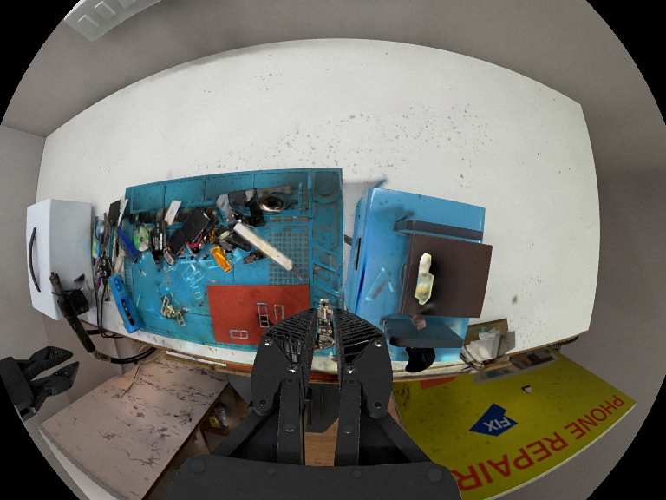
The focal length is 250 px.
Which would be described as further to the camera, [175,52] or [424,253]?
[175,52]

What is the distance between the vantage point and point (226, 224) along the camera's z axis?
37.0 centimetres

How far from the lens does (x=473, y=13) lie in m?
0.222

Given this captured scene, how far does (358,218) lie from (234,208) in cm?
19.7

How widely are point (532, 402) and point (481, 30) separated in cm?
108.0

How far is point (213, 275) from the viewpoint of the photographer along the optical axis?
375 millimetres

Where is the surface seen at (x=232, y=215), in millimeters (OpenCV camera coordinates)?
(-159, -54, 364)

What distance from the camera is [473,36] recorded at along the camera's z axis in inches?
11.07

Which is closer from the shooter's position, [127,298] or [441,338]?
[441,338]

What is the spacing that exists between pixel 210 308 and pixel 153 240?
0.170 m

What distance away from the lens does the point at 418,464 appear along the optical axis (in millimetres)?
47

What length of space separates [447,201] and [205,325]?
16.77 inches

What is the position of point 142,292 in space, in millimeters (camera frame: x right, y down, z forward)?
(-380, 84, 382)

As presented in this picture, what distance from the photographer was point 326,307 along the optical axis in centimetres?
17.5

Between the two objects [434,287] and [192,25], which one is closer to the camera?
[434,287]

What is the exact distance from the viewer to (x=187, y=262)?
14.77 inches

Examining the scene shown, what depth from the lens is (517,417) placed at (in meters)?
0.503
